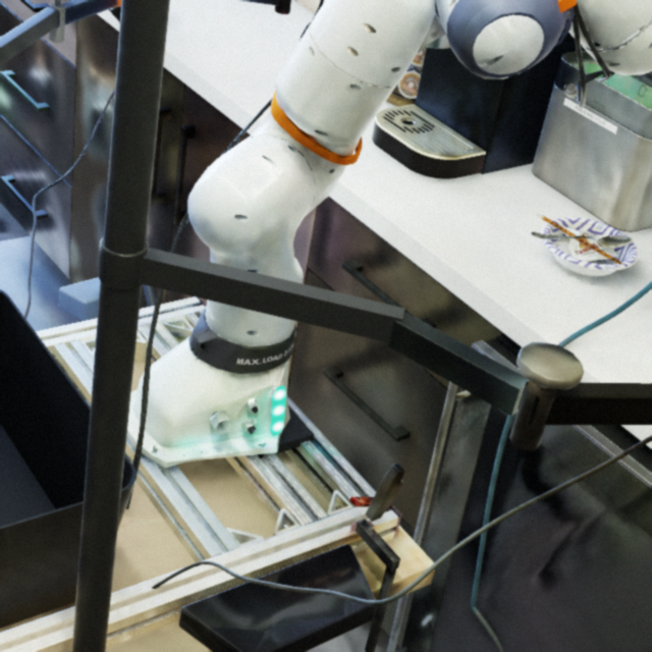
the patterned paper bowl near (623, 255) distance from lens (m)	1.87
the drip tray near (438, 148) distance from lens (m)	2.04
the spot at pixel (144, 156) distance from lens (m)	0.89
